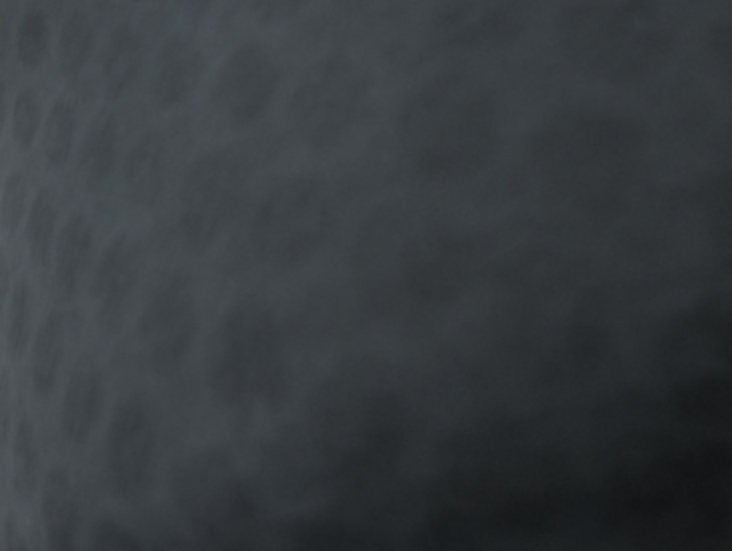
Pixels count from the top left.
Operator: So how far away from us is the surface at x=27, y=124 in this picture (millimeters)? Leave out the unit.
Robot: 38
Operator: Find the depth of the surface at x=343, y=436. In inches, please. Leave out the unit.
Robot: 0.8
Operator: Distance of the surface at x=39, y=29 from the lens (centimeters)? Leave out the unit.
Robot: 3.7
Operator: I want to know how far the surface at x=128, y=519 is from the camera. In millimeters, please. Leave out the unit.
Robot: 26
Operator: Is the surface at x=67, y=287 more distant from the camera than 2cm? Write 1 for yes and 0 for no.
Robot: 1
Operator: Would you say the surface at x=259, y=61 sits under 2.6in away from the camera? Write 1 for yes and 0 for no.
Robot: 1
